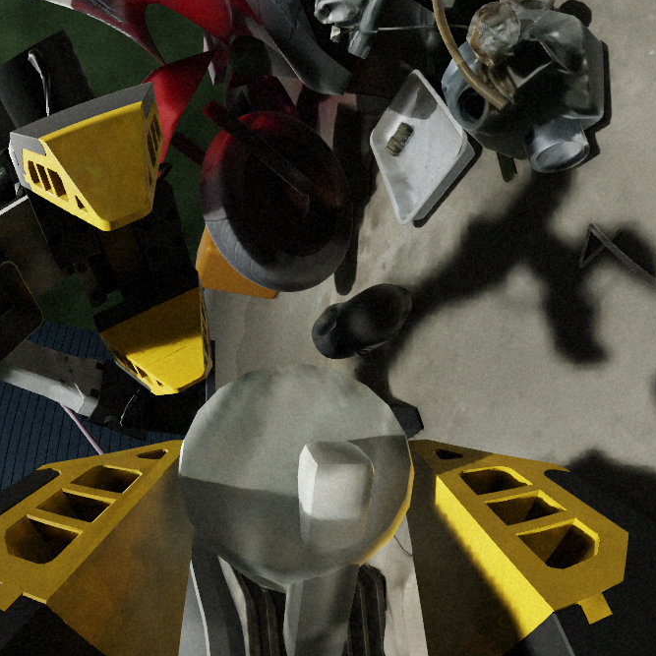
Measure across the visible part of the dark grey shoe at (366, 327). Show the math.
True span ≈ 11.8 cm
Edge pixels: (351, 298), (376, 347)
Apparent span = sqrt((376 - 351)^2 + (347 - 298)^2) = 55 px
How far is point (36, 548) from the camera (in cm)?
4.2
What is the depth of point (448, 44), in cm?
34.4
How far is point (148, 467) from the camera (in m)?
0.07
